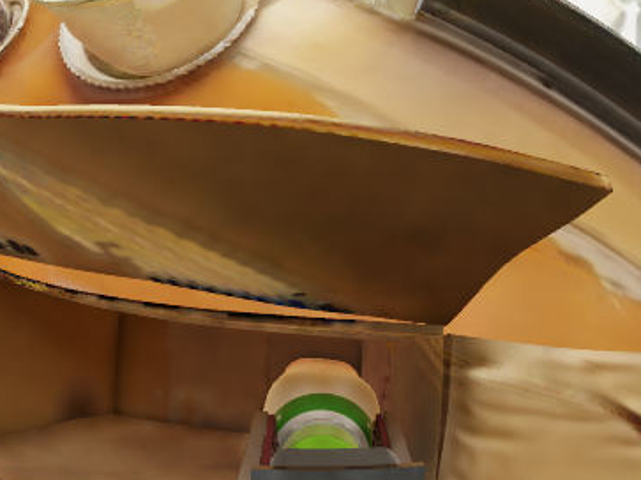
In terms of depth, which comes first from the camera: the potted tree near <138, 2> or the spot at pixel <36, 249>?
A) the spot at pixel <36, 249>
B) the potted tree near <138, 2>
Answer: A) the spot at pixel <36, 249>
Camera-to-spot at pixel <428, 337> range?
A) 24 centimetres
B) 14 centimetres
Answer: B) 14 centimetres
Camera-to-spot at pixel <124, 341> range?
A) 53 centimetres
B) 32 centimetres
C) 11 centimetres
D) 19 centimetres
Answer: B) 32 centimetres
Is the spot at pixel <16, 152> nearer to the point the photo was taken from than the spot at pixel <249, 362>?
A) Yes
B) No
Answer: A) Yes
distance from the potted tree near <138, 2> to the spot at pixel <249, 362>?
A) 18 centimetres
B) 29 centimetres
Answer: B) 29 centimetres
What's the depth to the spot at pixel <83, 193>?
A) 6 centimetres
B) 13 centimetres
C) 8 centimetres
Answer: C) 8 centimetres
